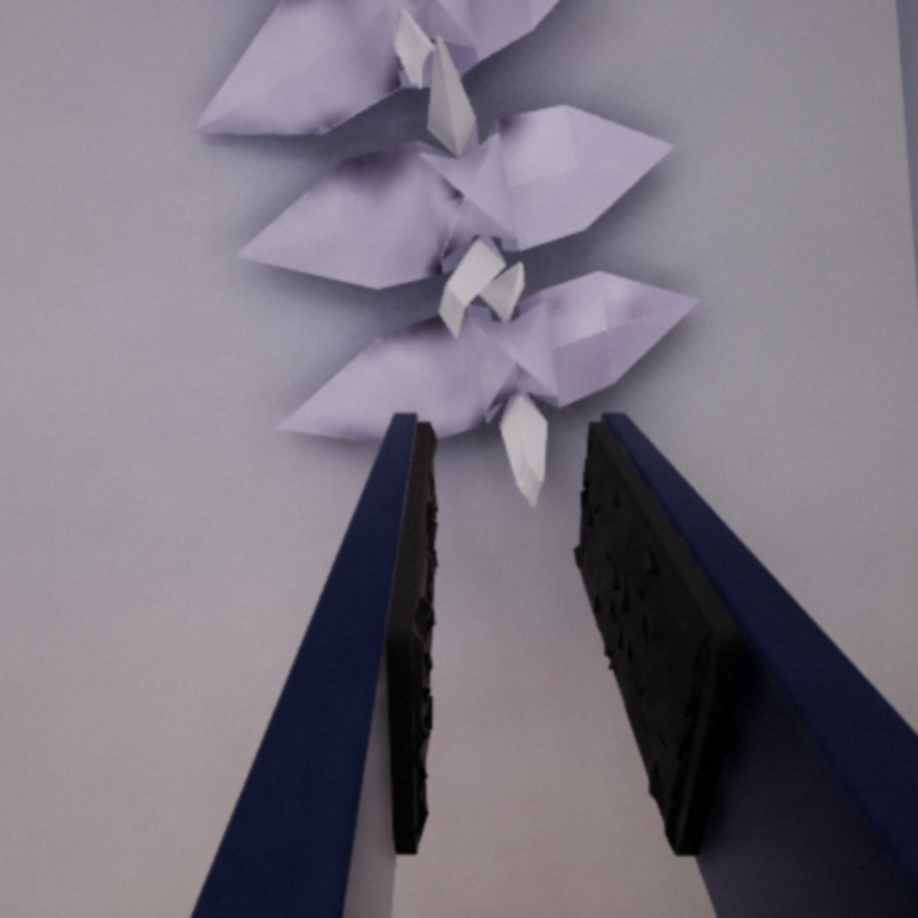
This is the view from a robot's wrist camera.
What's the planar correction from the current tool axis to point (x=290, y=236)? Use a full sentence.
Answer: In the plane at right angles to the fingers, the tool must move to align with point (x=290, y=236) by 0.038 m to the left and 0.037 m up.
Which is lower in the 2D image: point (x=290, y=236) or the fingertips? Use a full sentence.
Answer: The fingertips are lower in the 2D image.
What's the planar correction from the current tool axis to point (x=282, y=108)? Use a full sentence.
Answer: In the plane at right angles to the fingers, the tool must move to align with point (x=282, y=108) by 0.039 m to the left and 0.058 m up.
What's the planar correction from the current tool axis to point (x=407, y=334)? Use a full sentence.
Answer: In the plane at right angles to the fingers, the tool must move to align with point (x=407, y=334) by 0.017 m to the left and 0.019 m up.
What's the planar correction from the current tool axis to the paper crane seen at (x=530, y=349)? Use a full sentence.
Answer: In the plane at right angles to the fingers, the tool must move to align with the paper crane seen at (x=530, y=349) by 0.005 m to the right and 0.018 m up.
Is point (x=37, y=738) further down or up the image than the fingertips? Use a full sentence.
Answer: In the image, point (x=37, y=738) appears further down.
